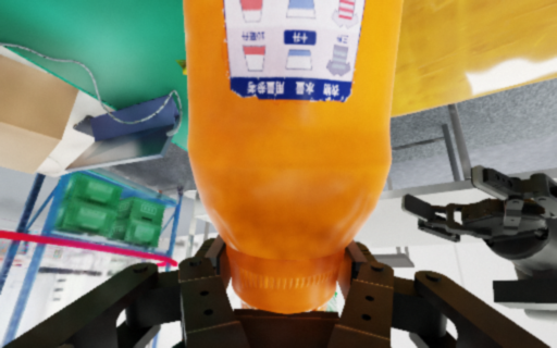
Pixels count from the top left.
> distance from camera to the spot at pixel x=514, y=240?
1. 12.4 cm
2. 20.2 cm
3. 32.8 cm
3. 32.8 cm
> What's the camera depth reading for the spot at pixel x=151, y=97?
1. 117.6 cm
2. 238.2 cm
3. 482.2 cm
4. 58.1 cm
4. 58.1 cm
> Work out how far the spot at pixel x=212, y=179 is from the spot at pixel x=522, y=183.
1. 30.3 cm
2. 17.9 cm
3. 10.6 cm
1. 30.3 cm
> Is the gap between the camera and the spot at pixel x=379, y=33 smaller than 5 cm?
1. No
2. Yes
1. No
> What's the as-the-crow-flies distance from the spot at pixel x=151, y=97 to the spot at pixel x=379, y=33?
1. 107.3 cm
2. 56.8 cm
2. 56.8 cm
